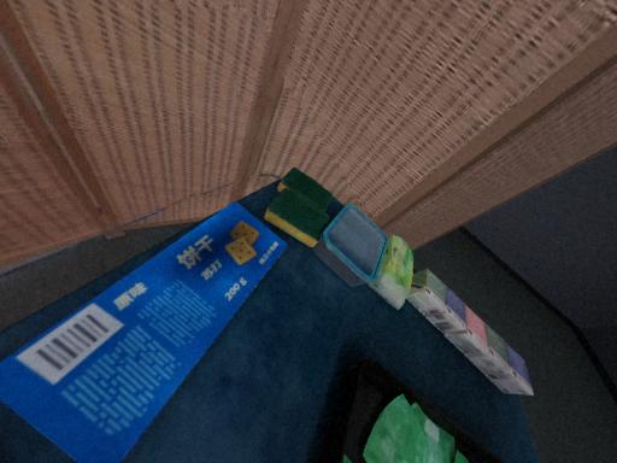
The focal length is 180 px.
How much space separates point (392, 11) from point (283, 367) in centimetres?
66.5

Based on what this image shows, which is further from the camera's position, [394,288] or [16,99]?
[16,99]

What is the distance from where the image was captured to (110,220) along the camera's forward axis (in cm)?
72.5

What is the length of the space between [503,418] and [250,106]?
98.9 centimetres

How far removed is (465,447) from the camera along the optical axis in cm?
25.5

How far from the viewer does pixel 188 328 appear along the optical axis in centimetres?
15.7

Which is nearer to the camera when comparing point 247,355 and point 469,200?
point 247,355

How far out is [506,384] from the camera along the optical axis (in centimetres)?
35.2

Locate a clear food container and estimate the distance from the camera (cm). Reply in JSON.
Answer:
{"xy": [328, 258], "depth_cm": 31.2}

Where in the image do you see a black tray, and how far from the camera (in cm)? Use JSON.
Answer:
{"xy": [360, 418], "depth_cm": 22.3}

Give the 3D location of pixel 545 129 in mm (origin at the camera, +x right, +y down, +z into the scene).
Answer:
(506, -218, 386)

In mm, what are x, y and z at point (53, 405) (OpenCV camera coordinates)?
(-154, 105, 109)

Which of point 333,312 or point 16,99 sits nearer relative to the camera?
point 333,312

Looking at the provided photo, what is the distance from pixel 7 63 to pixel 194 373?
25.36 inches

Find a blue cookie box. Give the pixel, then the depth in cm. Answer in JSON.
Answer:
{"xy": [98, 381], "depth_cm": 12.1}

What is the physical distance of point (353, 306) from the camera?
0.310 metres

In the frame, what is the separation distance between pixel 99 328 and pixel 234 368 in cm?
12.3

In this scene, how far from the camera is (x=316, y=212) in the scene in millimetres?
346

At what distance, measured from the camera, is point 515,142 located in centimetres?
40.0

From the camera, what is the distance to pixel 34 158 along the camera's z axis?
17.63 inches
